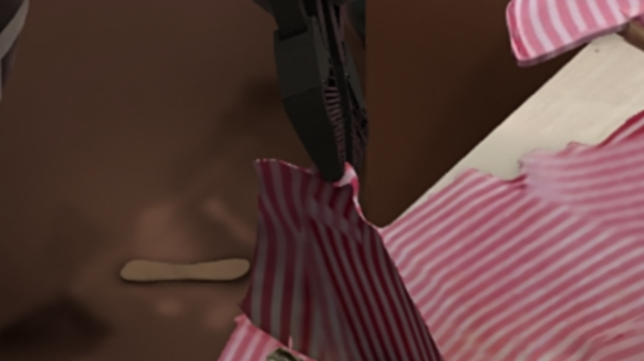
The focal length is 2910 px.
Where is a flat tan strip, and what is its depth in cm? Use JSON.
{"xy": [132, 268], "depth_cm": 322.7}
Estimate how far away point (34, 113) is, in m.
3.406
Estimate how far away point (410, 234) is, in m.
2.251
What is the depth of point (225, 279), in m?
3.221
